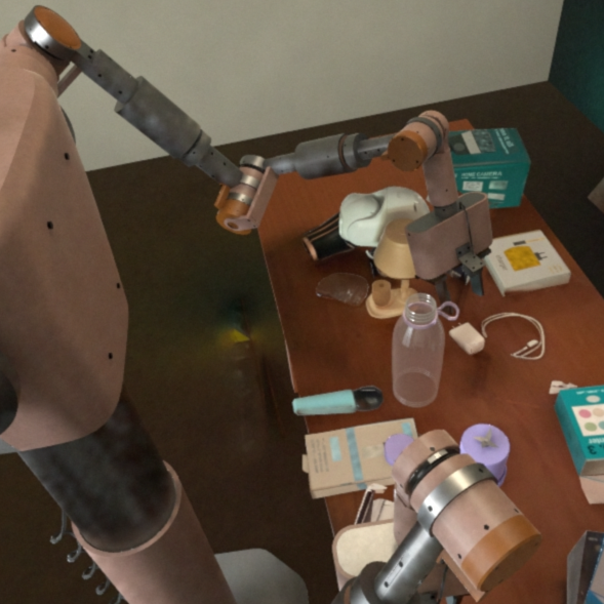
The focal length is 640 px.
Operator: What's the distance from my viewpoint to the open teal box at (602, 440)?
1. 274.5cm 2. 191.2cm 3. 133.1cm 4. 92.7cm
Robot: 4. 92.7cm
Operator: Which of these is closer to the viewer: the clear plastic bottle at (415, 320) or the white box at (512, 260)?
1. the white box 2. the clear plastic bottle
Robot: 2. the clear plastic bottle
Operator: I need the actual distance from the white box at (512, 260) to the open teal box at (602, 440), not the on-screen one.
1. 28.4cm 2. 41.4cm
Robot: 2. 41.4cm
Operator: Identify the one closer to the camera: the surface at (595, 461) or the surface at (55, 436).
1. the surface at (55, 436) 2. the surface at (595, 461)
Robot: 1. the surface at (55, 436)
